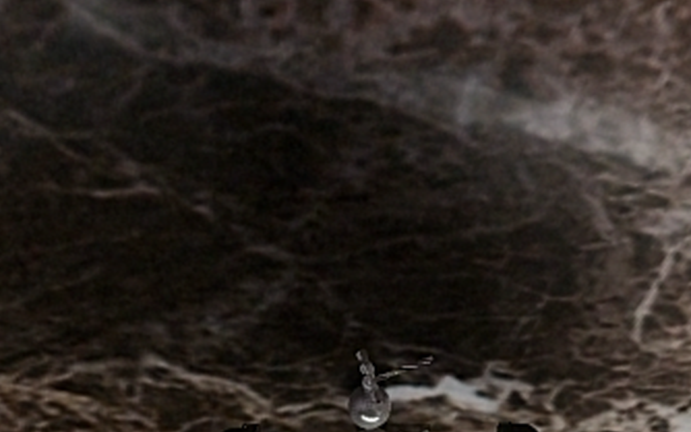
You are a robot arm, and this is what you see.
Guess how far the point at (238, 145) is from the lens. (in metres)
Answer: Roughly 0.088 m
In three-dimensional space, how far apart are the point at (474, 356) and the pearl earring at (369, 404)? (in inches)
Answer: Roughly 0.7 in
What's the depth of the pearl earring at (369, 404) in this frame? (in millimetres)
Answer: Roughly 109 mm
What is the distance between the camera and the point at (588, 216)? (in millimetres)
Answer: Roughly 91 mm
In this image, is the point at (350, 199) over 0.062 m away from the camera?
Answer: Yes
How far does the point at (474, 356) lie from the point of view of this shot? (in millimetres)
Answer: Roughly 109 mm
